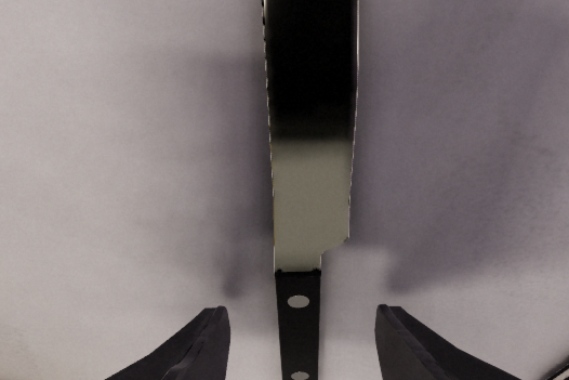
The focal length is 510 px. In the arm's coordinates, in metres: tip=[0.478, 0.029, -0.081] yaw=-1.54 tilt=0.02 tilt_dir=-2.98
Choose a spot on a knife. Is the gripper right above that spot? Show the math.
Knife: at (316, 179)
Where the gripper would land: (301, 292)
Error right in the image ~ 0.004 m
Error up in the image ~ 0.041 m
Image right, in the arm's axes = (cos(yaw), sin(yaw)) = (cos(-1.54), sin(-1.54)) = (0.031, -1.000)
Image up, in the arm's axes = (-sin(yaw), cos(yaw)) = (1.000, 0.031)
Move = error right * image right + error up * image up = 0.004 * (0.031, -1.000) + 0.041 * (1.000, 0.031) = (0.041, -0.003) m
Goal = tip + move = (0.478, 0.029) + (0.041, -0.003) = (0.519, 0.026) m
Length of the move = sqrt(0.041**2 + (-0.003)**2) = 0.041 m
Lined up (within 0.02 m)? 0.041 >= 0.02, so no
